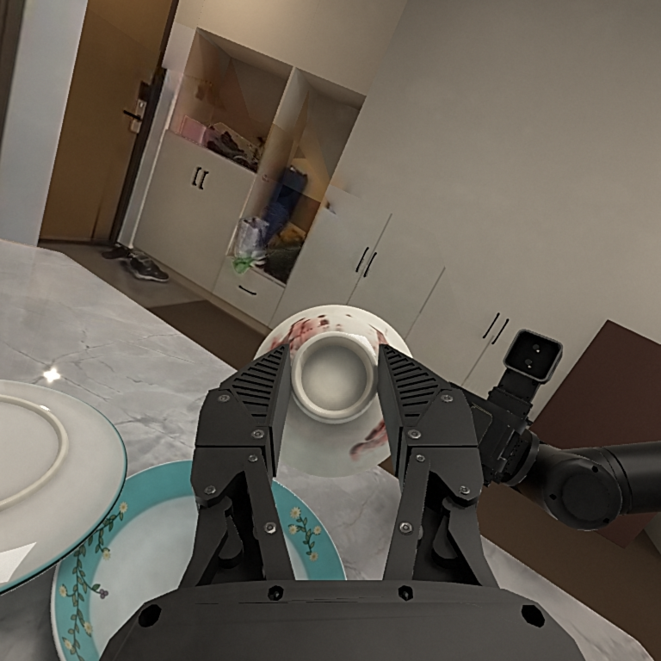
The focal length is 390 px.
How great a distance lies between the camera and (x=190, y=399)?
0.488 m

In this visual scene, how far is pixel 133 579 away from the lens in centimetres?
27.1

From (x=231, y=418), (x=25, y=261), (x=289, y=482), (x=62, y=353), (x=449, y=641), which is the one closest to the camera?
(x=449, y=641)

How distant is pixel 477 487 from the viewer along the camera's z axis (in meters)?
0.114

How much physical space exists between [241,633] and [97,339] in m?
0.541

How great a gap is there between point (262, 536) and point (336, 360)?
124 mm

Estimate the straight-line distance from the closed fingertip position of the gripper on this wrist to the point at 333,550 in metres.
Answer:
0.214

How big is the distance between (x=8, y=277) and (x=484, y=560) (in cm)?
69.6

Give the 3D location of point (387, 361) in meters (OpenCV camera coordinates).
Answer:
(0.027, 0.014, 0.182)

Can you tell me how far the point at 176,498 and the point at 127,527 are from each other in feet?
0.147

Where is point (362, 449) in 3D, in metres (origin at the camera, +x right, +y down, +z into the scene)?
(0.019, 0.069, 0.225)

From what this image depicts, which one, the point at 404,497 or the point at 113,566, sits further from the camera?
the point at 113,566

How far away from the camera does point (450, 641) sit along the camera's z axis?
2.57 inches

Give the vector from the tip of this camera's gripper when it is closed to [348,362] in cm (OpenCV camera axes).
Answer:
(0.8, 0.0, 1.0)

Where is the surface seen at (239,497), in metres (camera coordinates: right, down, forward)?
(-0.029, 0.053, 0.124)

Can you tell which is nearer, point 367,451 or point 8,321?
point 367,451

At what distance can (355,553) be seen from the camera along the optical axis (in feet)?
1.255

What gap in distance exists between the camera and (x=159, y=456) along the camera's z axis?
0.386 m

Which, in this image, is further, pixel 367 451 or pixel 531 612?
pixel 367 451

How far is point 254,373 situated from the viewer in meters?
0.172

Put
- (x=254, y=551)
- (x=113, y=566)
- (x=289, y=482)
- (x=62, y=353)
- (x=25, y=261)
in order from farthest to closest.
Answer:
(x=25, y=261) > (x=62, y=353) > (x=289, y=482) > (x=113, y=566) > (x=254, y=551)

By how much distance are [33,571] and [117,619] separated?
7.6 centimetres

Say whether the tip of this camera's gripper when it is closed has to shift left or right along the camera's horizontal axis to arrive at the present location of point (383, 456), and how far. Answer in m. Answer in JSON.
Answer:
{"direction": "right", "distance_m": 0.032}

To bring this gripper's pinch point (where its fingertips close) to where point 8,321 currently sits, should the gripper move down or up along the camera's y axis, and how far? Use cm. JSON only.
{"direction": "up", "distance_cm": 2.9}

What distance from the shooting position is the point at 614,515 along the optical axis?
402mm

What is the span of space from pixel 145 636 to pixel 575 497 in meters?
0.467

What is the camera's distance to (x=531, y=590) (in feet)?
1.460
